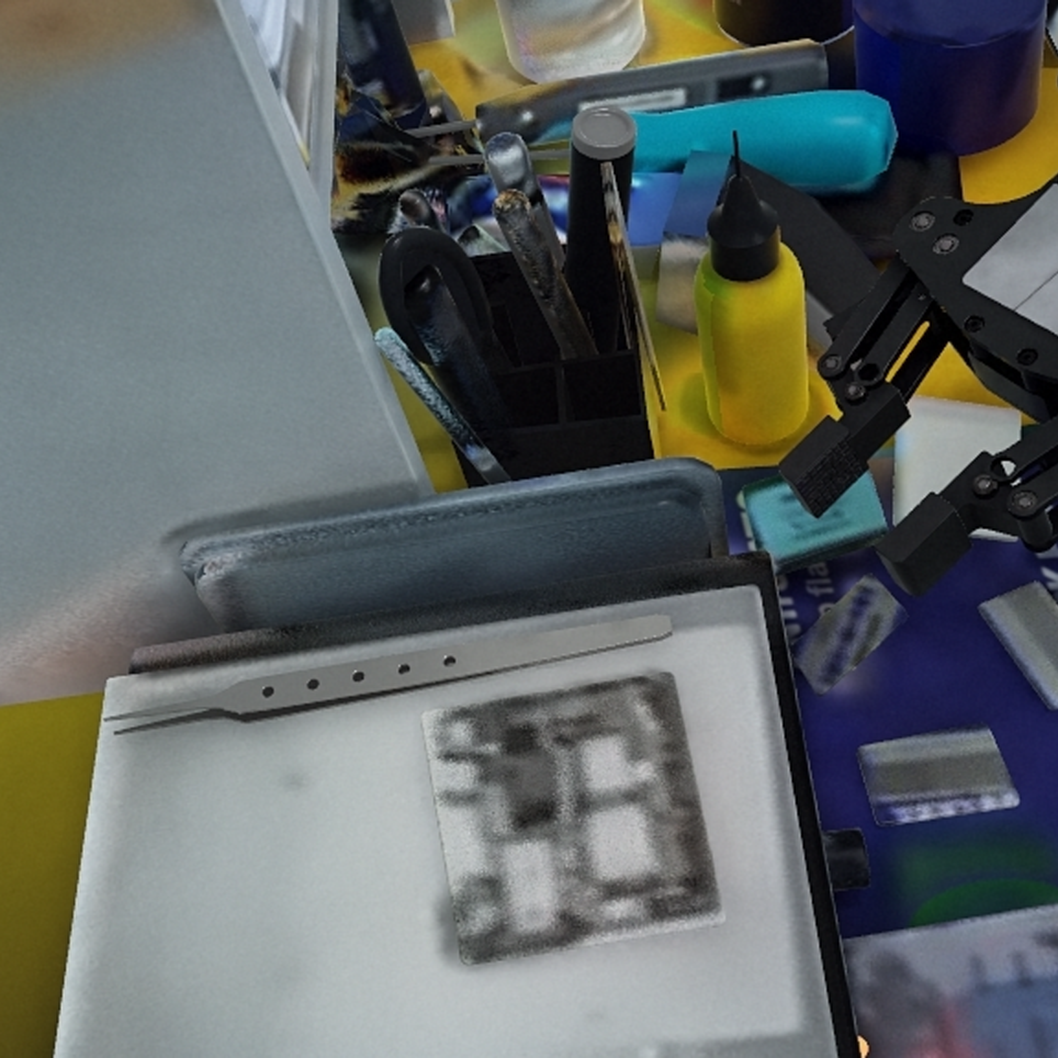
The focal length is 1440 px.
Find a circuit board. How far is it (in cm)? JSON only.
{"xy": [618, 788], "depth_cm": 36.0}
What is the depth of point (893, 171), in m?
0.531
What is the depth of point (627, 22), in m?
0.592
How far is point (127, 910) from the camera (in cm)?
37.0
